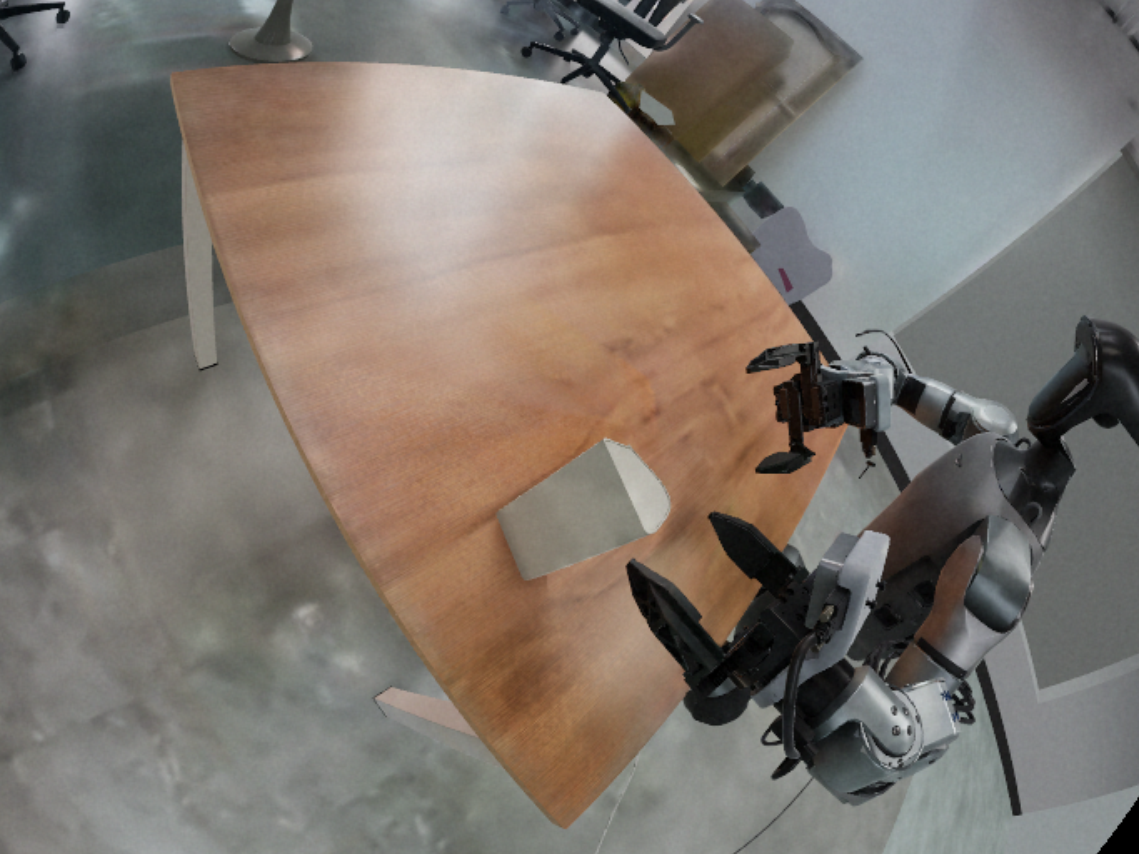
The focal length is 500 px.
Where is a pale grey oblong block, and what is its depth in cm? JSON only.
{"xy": [559, 507], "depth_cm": 35.9}
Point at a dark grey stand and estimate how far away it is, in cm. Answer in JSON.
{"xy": [269, 39], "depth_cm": 129.6}
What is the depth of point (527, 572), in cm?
40.8
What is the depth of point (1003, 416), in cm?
42.3
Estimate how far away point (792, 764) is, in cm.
19.5
